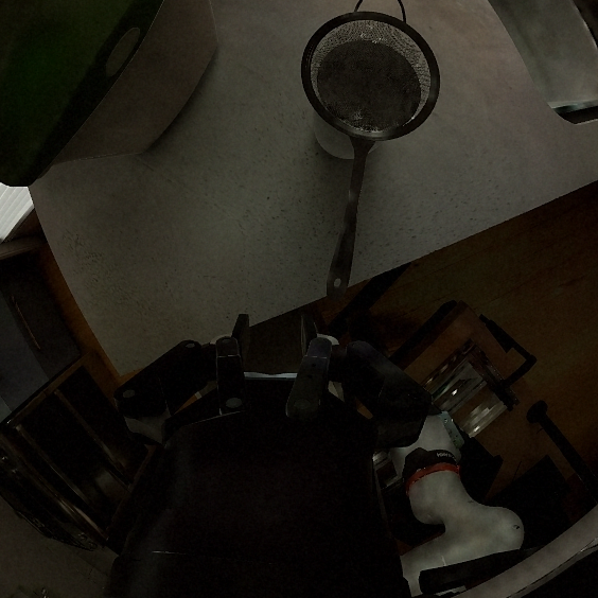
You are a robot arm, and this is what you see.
Input: would 30 cm of forward travel leave the gripper short of pixel column 446, row 116
[1] Yes
[2] No
Output: [2] No
Input: How does the arm need to move the fingertips, in the gripper frame, to reach the mesh strainer at pixel column 347, row 241?
[1] left 5.3 cm, then down 5.4 cm, then forward 3.3 cm
[2] right 5.3 cm, then up 5.4 cm, then forward 3.3 cm
[3] right 5.3 cm, then down 5.4 cm, then forward 3.3 cm
[4] left 5.3 cm, then up 5.4 cm, then forward 3.3 cm
Output: [2] right 5.3 cm, then up 5.4 cm, then forward 3.3 cm
Input: How much do I need to move up or down, in my own frame, to center the gripper on the bin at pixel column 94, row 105?
[1] up 17.0 cm
[2] down 17.0 cm
Output: [1] up 17.0 cm
Input: sideways and vertical correction to aim the gripper at pixel column 446, row 116?
[1] right 21.6 cm, then down 20.7 cm
[2] left 21.6 cm, then down 20.7 cm
[3] left 21.6 cm, then up 20.7 cm
[4] right 21.6 cm, then up 20.7 cm
Output: [4] right 21.6 cm, then up 20.7 cm
Input: What is the two-direction offset between the gripper axis and pixel column 139, row 91?
[1] right 13.3 cm, then up 20.0 cm
[2] left 13.3 cm, then down 20.0 cm
[3] right 13.3 cm, then down 20.0 cm
[4] left 13.3 cm, then up 20.0 cm
Output: [4] left 13.3 cm, then up 20.0 cm
Input: What's the gripper-frame vertical offset between the gripper's line and pixel column 224, row 200?
[1] down 8.0 cm
[2] up 8.0 cm
Output: [2] up 8.0 cm
Input: Whether the bin is to the gripper's right.
[1] No
[2] Yes
Output: [1] No
